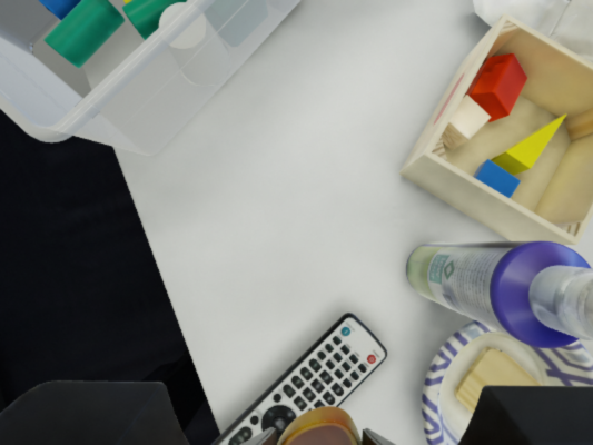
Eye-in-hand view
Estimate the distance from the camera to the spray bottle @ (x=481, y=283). 146 millimetres
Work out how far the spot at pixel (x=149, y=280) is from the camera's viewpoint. 1036 millimetres
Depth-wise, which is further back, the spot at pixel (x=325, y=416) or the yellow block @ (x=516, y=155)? the yellow block @ (x=516, y=155)
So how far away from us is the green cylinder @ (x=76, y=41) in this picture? 268 millimetres
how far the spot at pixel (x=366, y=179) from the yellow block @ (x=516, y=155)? 128 millimetres
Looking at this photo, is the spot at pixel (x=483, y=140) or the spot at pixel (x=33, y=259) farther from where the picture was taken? the spot at pixel (x=33, y=259)
